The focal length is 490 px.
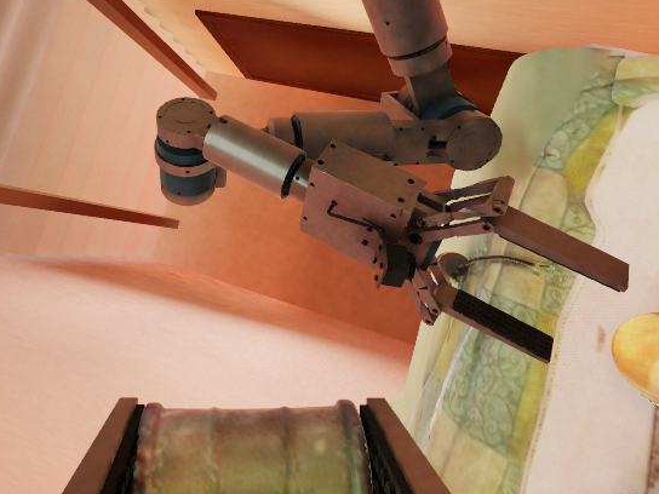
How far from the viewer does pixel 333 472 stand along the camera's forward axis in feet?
0.393

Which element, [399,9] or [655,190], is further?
[655,190]

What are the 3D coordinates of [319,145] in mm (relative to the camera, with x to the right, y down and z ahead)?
(-14, -104, 473)

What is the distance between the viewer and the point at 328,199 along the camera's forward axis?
0.399m

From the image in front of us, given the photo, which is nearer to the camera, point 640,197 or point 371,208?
point 371,208

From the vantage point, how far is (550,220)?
60.7 centimetres

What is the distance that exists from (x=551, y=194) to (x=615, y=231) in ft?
0.232

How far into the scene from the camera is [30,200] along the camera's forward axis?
161.6 cm

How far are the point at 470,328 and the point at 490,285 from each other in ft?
0.190

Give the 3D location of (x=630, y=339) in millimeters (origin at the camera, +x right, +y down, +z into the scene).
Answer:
(231, 60, 474)

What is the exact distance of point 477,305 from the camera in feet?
1.467

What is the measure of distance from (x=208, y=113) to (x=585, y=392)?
1.579 feet

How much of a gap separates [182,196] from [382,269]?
0.224m

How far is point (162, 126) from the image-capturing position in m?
0.420

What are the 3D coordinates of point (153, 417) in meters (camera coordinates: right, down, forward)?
(-0.042, 0.037, 0.119)

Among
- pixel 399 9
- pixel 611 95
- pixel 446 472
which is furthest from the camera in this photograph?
pixel 446 472

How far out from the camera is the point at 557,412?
61.3cm

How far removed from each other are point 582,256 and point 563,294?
263mm

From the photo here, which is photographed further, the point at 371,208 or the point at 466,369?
the point at 466,369

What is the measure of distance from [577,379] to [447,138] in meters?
0.282

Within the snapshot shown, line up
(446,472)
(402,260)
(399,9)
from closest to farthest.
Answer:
(402,260), (399,9), (446,472)

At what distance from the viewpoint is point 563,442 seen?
612 millimetres

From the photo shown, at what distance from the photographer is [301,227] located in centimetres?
44.1
